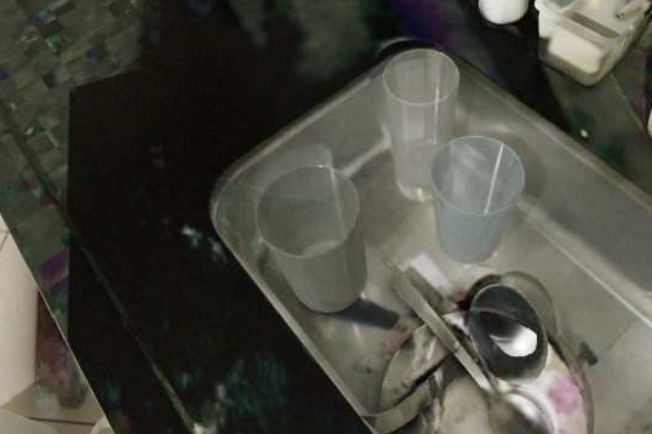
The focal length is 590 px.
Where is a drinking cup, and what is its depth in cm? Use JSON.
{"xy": [476, 184], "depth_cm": 62.2}
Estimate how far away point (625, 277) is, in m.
0.58
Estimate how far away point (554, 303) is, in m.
0.60
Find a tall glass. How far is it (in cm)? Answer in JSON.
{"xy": [410, 76], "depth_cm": 62.5}
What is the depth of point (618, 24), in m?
0.58
